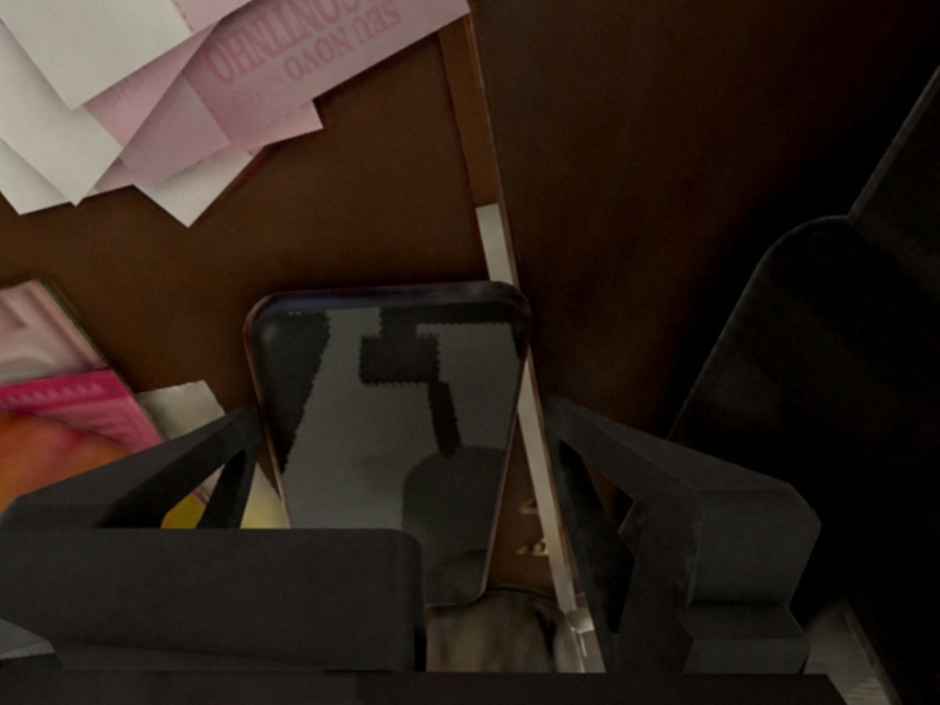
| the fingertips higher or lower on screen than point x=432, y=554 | higher |
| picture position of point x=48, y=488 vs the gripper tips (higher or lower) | lower |
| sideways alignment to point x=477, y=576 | 30mm to the right |
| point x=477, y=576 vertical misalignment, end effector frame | 85mm down |
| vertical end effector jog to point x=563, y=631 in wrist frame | 120mm down |
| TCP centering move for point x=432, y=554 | 11mm to the right, then 69mm down |
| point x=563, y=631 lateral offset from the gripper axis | 68mm to the right |
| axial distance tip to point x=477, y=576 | 13mm |
